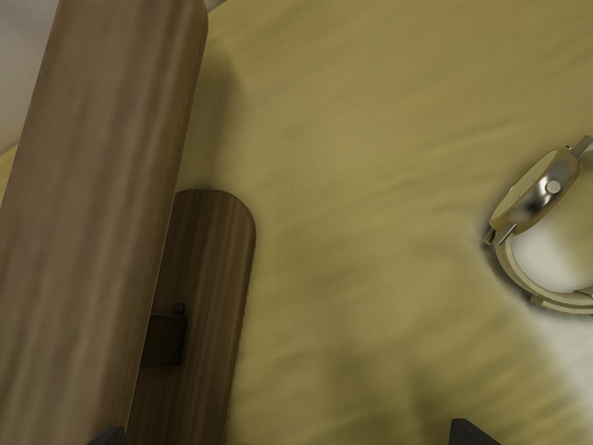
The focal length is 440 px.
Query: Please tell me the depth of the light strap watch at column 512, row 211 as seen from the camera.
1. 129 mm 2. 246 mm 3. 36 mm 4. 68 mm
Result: 1.
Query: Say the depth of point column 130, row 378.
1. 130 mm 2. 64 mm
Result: 1.
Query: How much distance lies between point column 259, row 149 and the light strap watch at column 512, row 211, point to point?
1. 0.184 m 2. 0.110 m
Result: 2.
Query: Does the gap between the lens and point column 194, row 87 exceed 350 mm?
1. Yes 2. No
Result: 2.
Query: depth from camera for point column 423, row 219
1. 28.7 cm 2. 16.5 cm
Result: 2.
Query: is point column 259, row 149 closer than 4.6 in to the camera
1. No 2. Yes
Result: 1.
